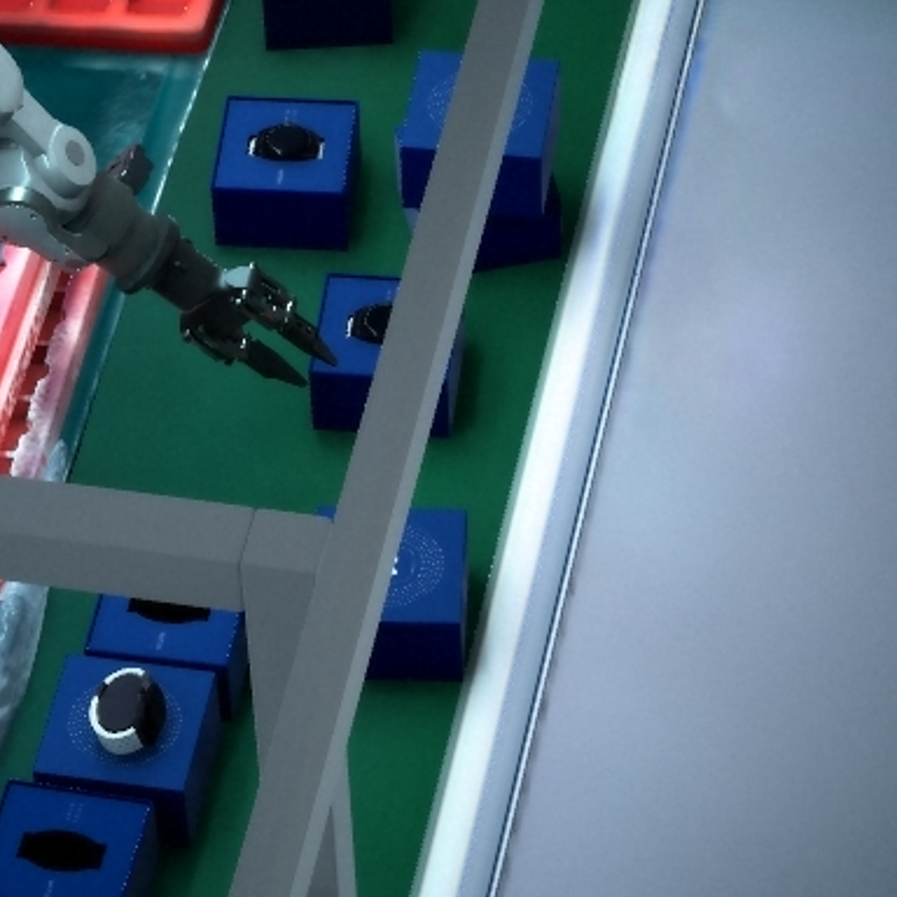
Grasp planning: width of the blue box at (x=267, y=199)? Give it in feet. Number only.
0.4
Depth reading at the blue box at (x=267, y=199)? Give it in feet. Number only.
13.5
